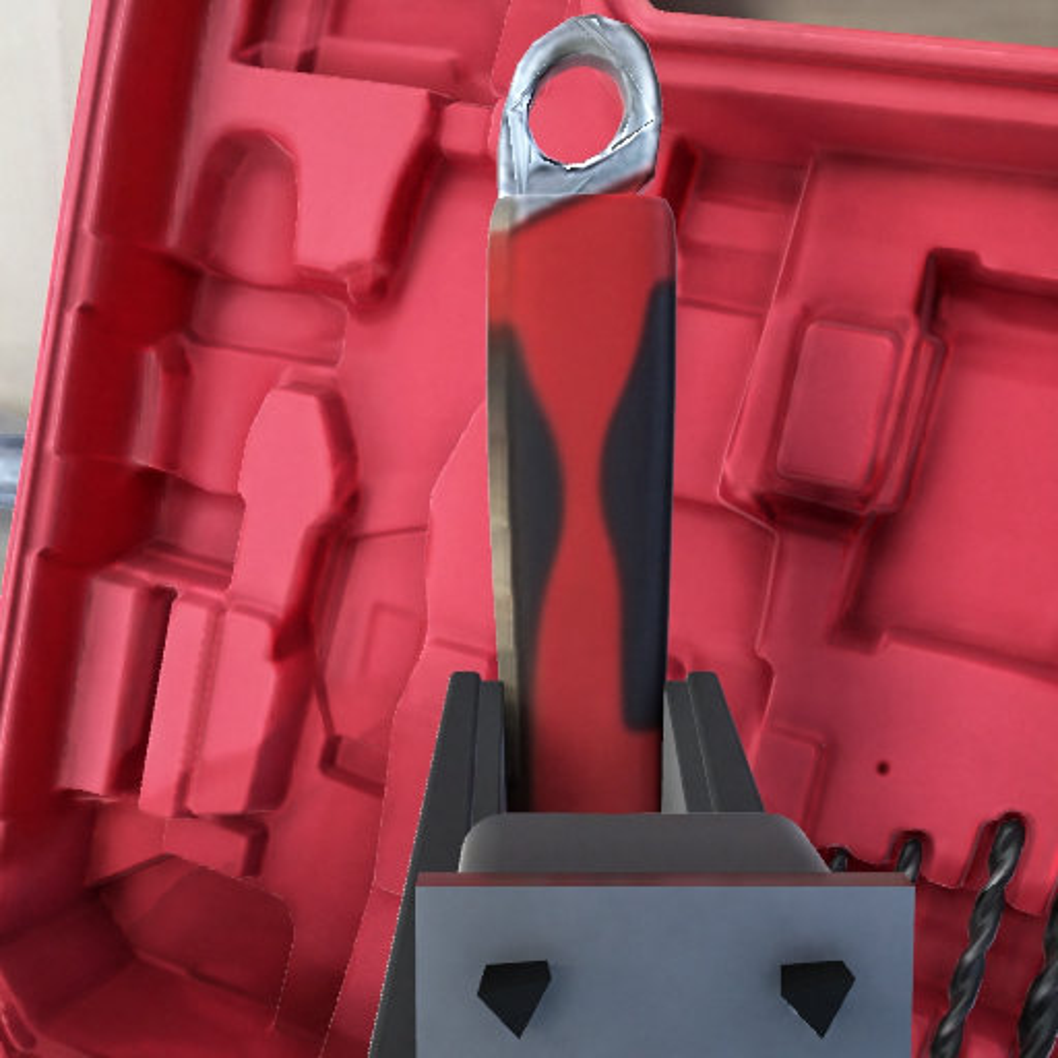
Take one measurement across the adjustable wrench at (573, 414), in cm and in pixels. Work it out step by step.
Actual span ≈ 2.5 cm
Endpoints: (487, 414), (675, 414)
Apparent span = 675 - 487 = 188 px
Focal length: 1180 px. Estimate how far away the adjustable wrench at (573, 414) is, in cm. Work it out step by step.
Depth = focal length · actual span / apparent span = 1180 · 2.5 / 188 = 15.7 cm
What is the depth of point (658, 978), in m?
0.06
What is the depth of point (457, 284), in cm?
24.7
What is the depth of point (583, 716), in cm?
15.6
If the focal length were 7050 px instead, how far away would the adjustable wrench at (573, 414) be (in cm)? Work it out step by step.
Depth = focal length · actual span / apparent span = 7050 · 2.5 / 188 = 93.8 cm
